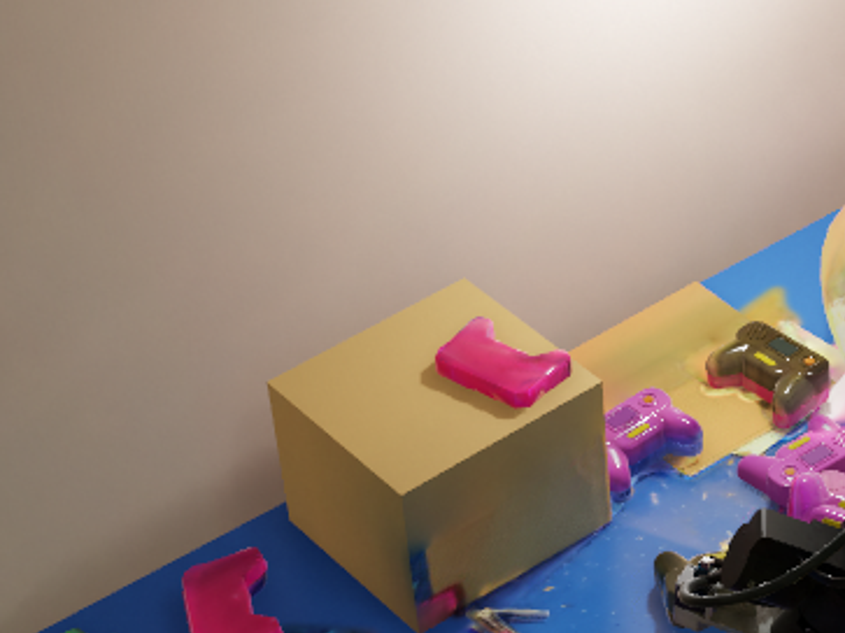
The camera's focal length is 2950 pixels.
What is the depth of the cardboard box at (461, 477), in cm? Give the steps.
Real size ≈ 26.8 cm
Edges: (370, 326), (519, 574)
Apparent size = √((519 - 370)² + (574 - 326)²) = 289 px
Depth = focal length · real size / apparent size = 2950 · 26.8 / 289 = 273.6 cm
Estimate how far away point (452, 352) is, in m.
2.675
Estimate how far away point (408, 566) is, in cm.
260.6
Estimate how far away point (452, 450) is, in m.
2.594
